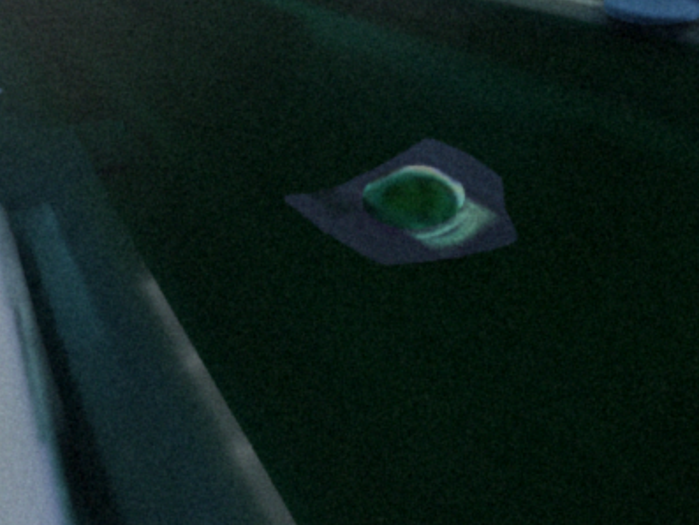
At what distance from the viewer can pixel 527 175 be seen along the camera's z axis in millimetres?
184

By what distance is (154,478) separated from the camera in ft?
0.373

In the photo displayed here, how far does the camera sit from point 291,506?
0.349 ft

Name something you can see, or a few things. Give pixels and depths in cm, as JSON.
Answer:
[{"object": "small zip bag", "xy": [456, 212], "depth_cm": 16.7}]

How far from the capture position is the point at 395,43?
297 millimetres

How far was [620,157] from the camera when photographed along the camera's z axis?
0.608 ft

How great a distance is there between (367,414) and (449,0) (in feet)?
1.096

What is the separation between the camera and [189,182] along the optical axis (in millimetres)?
209

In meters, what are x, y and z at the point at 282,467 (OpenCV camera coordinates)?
(-0.017, 0.052, 0.113)

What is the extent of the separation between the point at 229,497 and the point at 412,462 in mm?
46

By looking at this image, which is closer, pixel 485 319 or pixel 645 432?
pixel 645 432

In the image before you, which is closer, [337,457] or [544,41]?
[337,457]

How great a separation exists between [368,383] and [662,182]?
0.136 m

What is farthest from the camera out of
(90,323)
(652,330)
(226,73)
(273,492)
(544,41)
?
(226,73)

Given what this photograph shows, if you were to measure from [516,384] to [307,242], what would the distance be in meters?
0.088

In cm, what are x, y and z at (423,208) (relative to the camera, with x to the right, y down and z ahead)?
(2.7, -2.0, 17.1)

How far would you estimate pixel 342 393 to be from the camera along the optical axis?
0.411 ft

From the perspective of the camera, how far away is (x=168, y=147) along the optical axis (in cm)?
23.5
